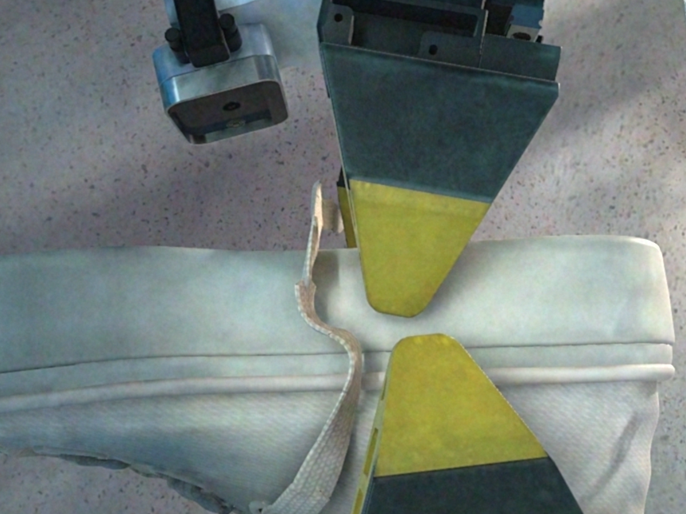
Camera-to-point at 167,488 range?
0.447 m

What's the camera depth reading for the shoelace at pixel 315,481?
0.178 m

Between the point at 463,429 and the point at 298,477, how much farther out is the latter?
0.038 m

Work out how far the shoelace at pixel 315,481 is from the point at 532,32.
0.139 m

Which sits closer to the camera, the point at 304,248 or the point at 487,56, in this frame?
The point at 487,56

Work out how far the point at 298,477 is from the point at 304,248.
0.315 m

how far away is the point at 532,32 from the camera in this shot
0.199 m

Is the camera more than 0.3 m away from the point at 10,229? Reply YES or NO.
YES

